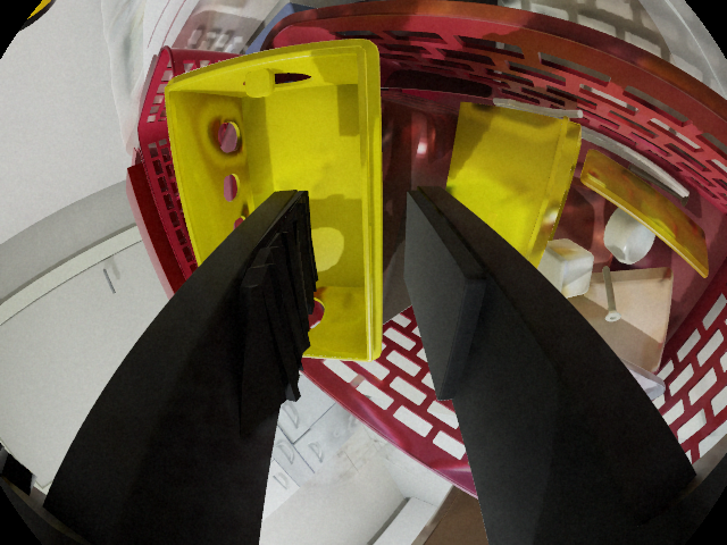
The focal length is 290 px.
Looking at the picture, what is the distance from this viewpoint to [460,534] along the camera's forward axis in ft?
0.993

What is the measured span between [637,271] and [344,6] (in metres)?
0.150

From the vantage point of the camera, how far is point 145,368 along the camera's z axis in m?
0.020

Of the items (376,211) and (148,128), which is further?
(148,128)

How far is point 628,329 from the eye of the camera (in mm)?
97

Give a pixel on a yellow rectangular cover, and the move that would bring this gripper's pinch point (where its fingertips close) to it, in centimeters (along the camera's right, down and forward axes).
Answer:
(620, 194), offset (9.7, -1.9, -0.6)

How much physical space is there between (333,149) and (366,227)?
0.047 m

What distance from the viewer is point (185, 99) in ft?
0.211

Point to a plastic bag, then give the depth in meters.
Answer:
(124,112), 0.253 meters

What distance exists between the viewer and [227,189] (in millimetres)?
137

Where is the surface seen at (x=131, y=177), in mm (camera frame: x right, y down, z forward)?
(-283, -116, 261)

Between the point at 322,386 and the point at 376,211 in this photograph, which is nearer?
the point at 376,211

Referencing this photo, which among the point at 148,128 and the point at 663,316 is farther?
the point at 148,128

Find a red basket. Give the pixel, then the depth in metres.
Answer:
[144,132], 0.240 metres

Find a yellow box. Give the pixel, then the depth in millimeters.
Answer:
(287, 124), 98 millimeters

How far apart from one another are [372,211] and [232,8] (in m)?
0.227

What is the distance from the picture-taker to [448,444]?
5.235 ft

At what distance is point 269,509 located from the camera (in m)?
1.212

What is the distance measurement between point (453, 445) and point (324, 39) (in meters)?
1.990

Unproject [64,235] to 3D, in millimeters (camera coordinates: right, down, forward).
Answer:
(-1412, -174, 837)

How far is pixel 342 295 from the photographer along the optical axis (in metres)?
0.127
